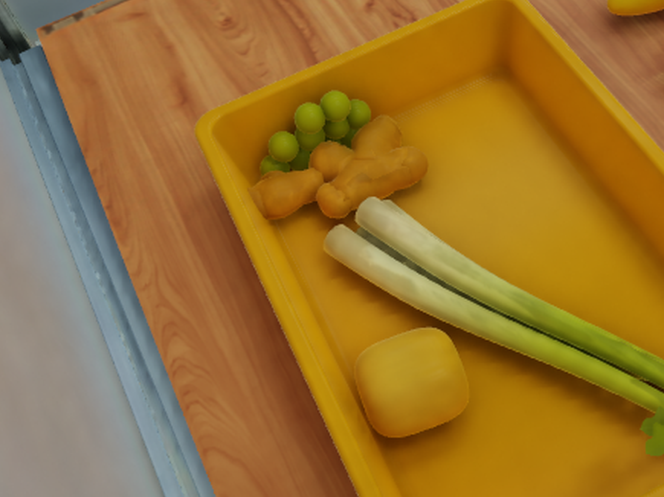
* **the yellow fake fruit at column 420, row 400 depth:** 53 cm.
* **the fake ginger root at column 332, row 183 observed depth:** 65 cm.
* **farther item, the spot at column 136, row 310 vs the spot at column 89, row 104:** The spot at column 89, row 104.
